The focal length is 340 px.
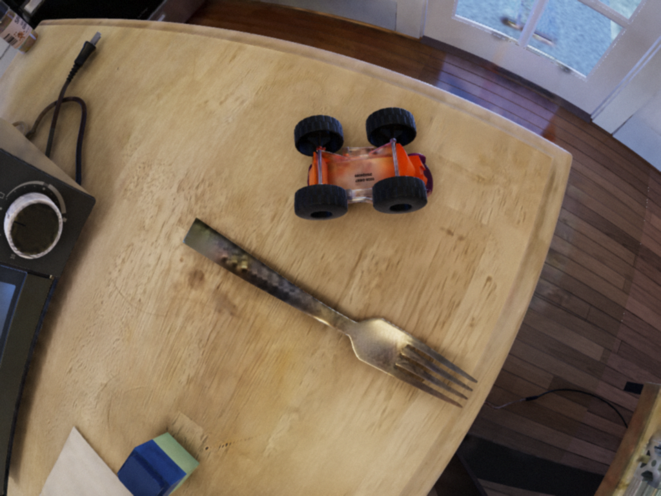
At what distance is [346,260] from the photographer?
203 mm

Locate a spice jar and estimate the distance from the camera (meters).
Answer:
(11, 30), 0.279 meters

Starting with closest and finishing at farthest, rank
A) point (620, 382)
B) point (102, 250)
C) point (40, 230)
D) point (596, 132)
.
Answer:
1. point (40, 230)
2. point (102, 250)
3. point (620, 382)
4. point (596, 132)

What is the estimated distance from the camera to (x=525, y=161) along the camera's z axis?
0.658 ft

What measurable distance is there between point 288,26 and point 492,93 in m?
0.970

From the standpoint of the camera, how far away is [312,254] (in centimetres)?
20.7

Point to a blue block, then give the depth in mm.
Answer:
(143,460), 155 mm

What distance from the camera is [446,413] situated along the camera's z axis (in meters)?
0.178

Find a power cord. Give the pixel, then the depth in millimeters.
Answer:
[90, 46], 266 millimeters

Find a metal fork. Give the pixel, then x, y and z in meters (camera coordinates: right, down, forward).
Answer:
(375, 343), at (0.026, 0.055, 0.189)

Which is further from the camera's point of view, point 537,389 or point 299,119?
point 537,389

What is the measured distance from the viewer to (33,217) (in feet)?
0.511

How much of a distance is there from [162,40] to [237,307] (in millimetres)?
274

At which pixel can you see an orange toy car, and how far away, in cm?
(382, 178), 18.9 cm

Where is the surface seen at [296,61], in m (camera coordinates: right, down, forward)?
(-0.026, -0.145, 0.238)

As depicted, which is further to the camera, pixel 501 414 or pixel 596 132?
pixel 596 132

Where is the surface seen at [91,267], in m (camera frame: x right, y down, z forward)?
(-0.192, 0.015, 0.228)

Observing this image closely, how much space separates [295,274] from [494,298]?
0.400ft

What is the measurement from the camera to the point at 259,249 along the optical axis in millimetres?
212

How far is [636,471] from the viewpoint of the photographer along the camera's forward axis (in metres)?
0.174

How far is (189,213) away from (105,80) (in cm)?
20.6

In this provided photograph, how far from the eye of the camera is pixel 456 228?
19.9 cm
